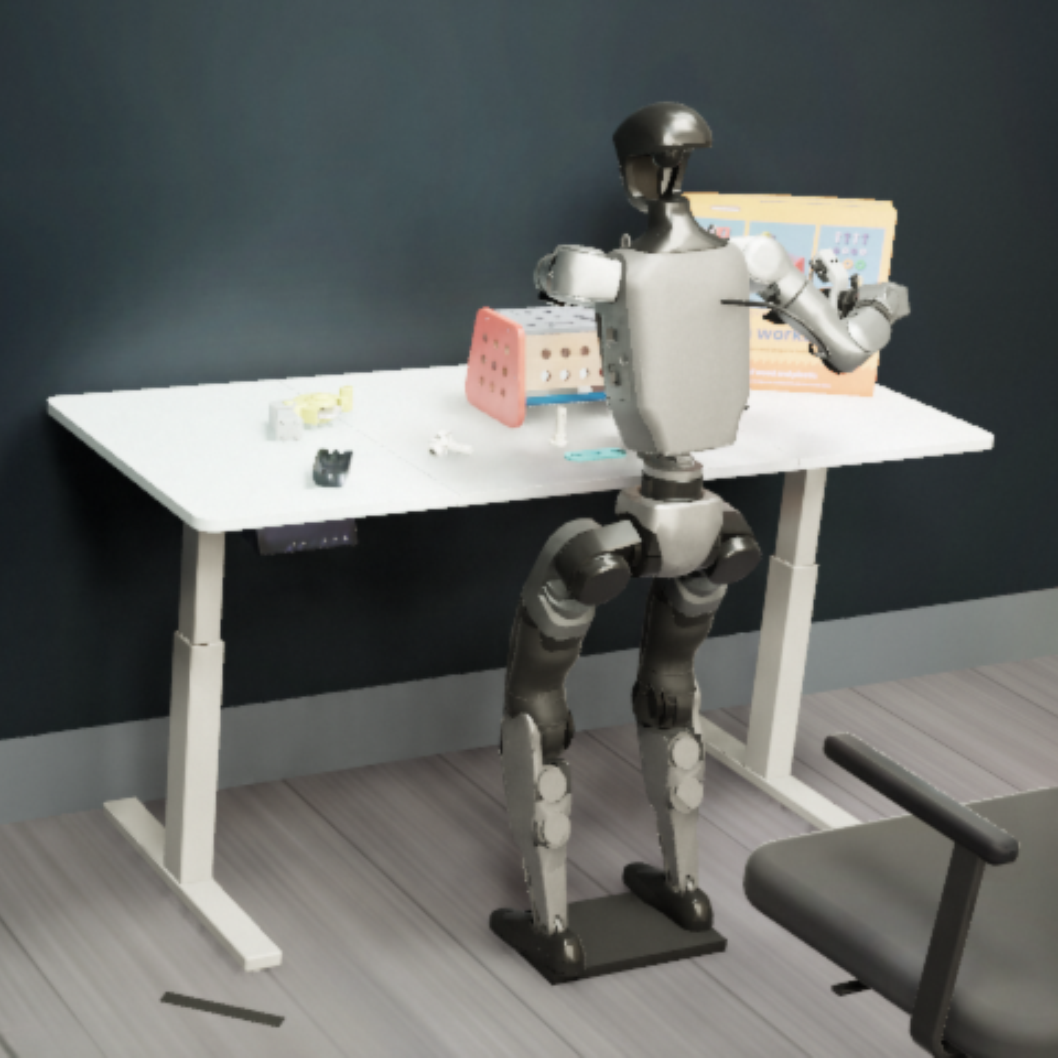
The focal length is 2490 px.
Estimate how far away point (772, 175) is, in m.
4.395
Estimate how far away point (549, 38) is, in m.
4.083
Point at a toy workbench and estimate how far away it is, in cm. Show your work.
Pixel: (508, 344)
Edge pixels: (532, 308), (536, 405)
Size in pixels = √((536 - 532)² + (405 - 308)²) = 97 px
Actual size ≈ 15.2 cm
Depth = focal length × actual size / size in pixels = 2490 × 15.2 / 97 = 390.2 cm
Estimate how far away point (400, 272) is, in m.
4.090
